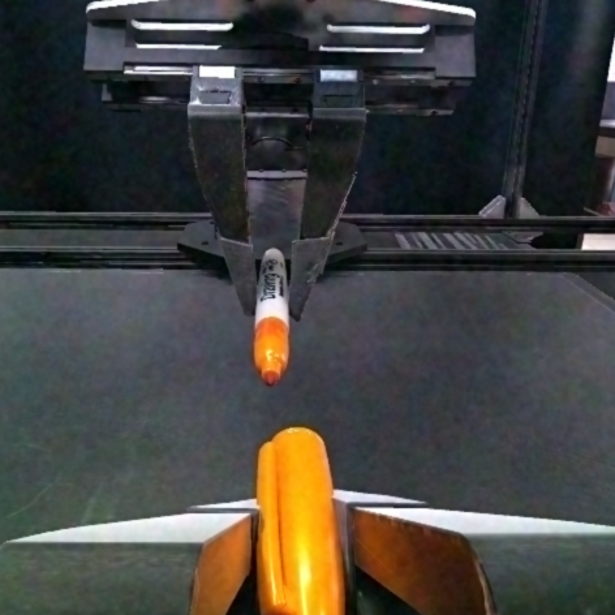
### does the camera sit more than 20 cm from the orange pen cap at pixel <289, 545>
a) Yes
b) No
b

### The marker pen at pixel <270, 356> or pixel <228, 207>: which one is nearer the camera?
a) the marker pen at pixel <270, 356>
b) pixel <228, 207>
a

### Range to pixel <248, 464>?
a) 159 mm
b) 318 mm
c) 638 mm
b

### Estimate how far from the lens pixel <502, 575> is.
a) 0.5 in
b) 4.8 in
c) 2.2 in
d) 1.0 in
c

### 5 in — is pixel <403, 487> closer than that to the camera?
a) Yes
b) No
b

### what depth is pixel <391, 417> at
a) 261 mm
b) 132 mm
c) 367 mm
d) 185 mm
c

